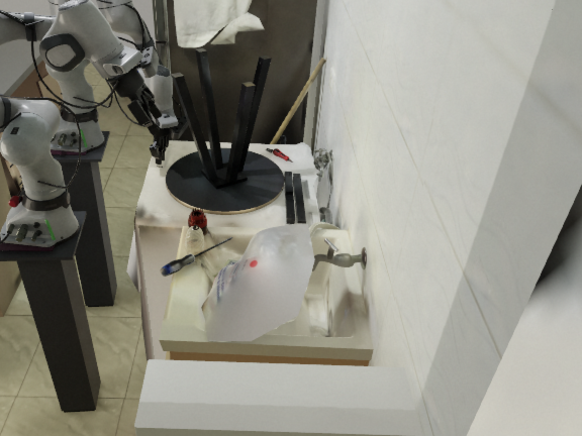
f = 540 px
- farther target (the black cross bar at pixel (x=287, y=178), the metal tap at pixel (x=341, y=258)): black cross bar
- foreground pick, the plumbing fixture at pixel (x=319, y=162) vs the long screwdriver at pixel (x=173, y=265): long screwdriver
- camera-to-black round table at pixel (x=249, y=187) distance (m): 1.91
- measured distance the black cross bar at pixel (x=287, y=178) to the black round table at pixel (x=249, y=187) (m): 0.15
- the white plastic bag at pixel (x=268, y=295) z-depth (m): 1.26
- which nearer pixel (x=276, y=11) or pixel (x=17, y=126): pixel (x=17, y=126)
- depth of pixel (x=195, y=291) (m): 1.38
